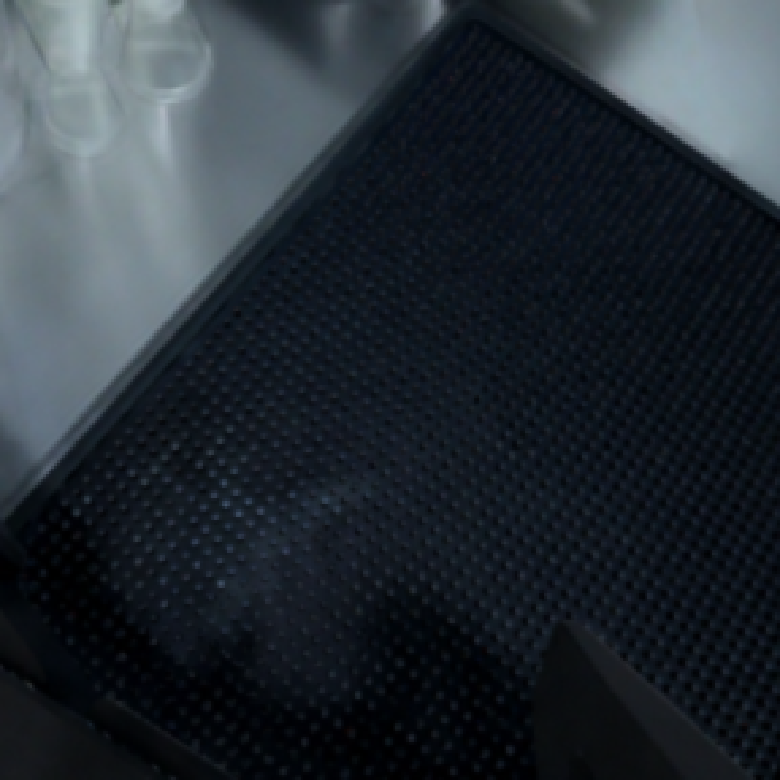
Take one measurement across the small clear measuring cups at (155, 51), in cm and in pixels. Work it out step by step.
Real size ≈ 4.0 cm
Opposite edges: (121, 51), (211, 51)
Size in the image = 211 − 121 = 90 px
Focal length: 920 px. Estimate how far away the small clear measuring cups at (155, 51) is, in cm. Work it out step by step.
Depth = focal length × real size / size in the image = 920 × 4.0 / 90 = 40.9 cm
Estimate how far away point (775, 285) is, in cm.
42.2
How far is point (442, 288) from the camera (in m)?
0.402
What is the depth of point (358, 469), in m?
0.379
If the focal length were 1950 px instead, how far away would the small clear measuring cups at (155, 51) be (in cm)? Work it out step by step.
Depth = focal length × real size / size in the image = 1950 × 4.0 / 90 = 86.7 cm
